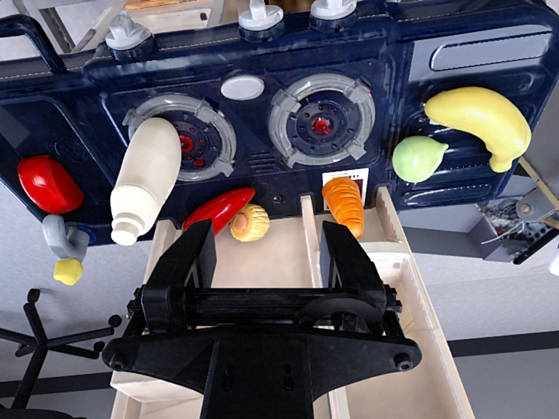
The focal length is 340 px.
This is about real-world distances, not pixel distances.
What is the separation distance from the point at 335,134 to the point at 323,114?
2.2 centimetres

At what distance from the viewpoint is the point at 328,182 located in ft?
1.03

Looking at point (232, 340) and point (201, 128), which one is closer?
point (232, 340)

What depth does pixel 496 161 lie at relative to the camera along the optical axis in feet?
0.91

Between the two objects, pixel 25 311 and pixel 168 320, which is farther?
pixel 25 311

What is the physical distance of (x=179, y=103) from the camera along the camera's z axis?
9.63 inches

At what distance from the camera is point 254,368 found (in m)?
0.09

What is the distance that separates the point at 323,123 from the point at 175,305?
0.608ft

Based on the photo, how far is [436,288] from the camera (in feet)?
5.30

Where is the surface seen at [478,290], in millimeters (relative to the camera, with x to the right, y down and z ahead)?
(957, 390, 1655)

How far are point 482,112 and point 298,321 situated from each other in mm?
199

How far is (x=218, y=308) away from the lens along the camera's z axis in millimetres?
123

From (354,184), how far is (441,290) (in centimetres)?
155.0

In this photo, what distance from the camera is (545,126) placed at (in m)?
0.70

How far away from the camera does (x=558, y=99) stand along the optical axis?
69.5cm

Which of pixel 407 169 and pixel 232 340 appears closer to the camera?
pixel 232 340

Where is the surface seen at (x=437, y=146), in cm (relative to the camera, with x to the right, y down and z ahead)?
(12.1, -4.8, 26.2)

